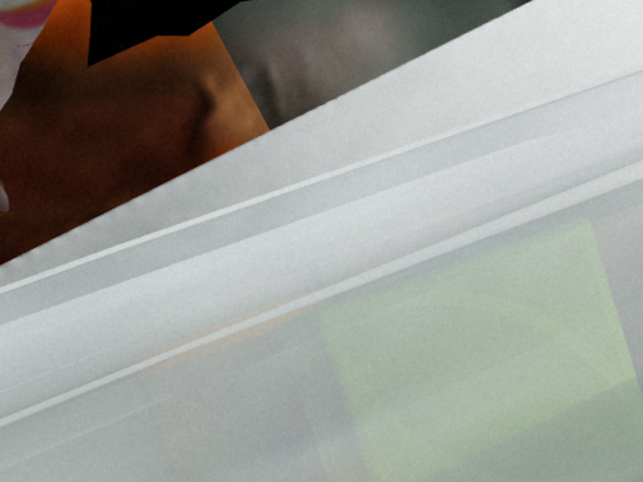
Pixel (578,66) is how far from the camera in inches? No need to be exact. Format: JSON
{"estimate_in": 13}
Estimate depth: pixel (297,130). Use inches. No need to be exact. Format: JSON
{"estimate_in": 12}
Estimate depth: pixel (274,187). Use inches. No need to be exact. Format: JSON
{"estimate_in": 12}
